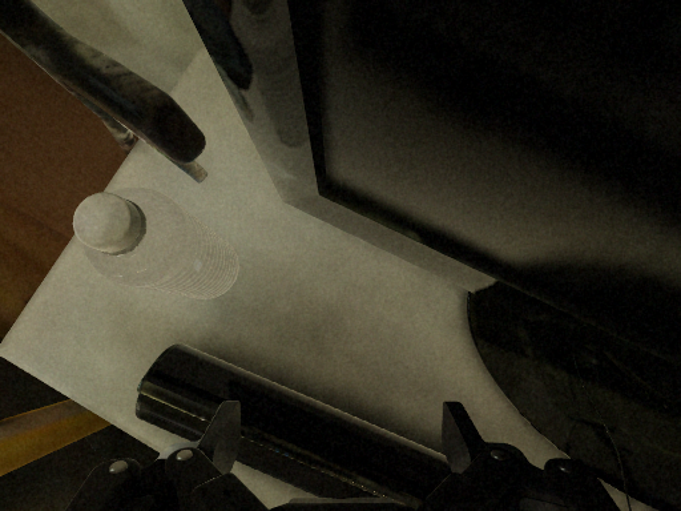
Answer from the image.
Report the point-to-point distance between the surface at (48,330) and the clear water bottle at (189,253). Report lengths in cm. Answer: 23.1 centimetres.
Compared to the clear water bottle at (189,253), how much farther from the lens is the surface at (297,341) in cm? Answer: 13.2 centimetres.
50 centimetres: is the surface at (631,301) farther than that from the camera? Answer: Nope.
In this image, is the surface at (426,170) over 34 centimetres away from the camera? Answer: Nope.
